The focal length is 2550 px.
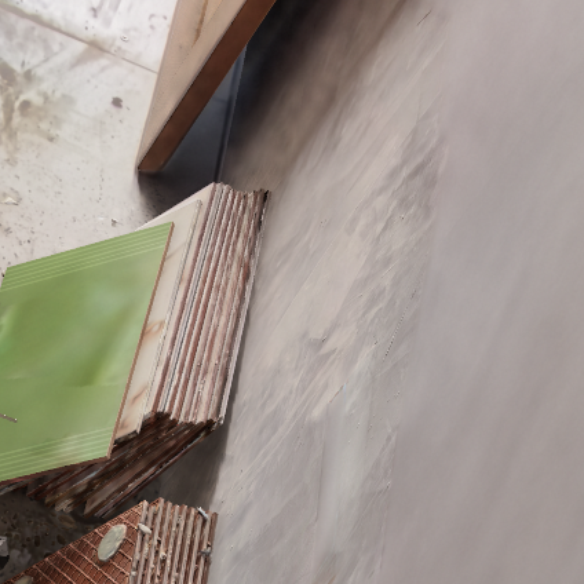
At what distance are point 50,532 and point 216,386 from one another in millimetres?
279

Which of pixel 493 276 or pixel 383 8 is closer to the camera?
pixel 493 276

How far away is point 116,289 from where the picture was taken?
3133 mm

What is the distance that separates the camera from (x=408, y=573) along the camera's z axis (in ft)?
7.30

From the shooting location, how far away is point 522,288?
7.302 feet

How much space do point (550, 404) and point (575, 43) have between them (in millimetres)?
431

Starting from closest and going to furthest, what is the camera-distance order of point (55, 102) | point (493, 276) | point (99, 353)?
point (493, 276) → point (99, 353) → point (55, 102)

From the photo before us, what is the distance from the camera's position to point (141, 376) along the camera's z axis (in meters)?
2.99

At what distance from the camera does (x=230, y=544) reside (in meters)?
2.77

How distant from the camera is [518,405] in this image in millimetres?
2126

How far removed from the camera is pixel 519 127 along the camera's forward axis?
2402 mm

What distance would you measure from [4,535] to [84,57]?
0.84 m

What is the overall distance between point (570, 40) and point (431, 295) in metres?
0.28

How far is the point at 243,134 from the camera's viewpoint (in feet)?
11.63

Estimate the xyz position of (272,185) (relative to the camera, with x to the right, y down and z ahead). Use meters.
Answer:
(-0.025, -0.136, 3.250)

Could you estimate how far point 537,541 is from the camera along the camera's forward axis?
197.4 cm

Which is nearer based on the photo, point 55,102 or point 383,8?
point 383,8

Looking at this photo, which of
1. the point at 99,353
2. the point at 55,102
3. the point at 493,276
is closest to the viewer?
the point at 493,276

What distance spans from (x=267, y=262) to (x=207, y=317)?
109 millimetres

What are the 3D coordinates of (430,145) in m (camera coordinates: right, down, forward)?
(0.145, -0.153, 2.661)

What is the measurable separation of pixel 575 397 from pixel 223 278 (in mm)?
1140

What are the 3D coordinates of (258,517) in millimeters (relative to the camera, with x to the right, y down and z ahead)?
(-36, 240, 2720)
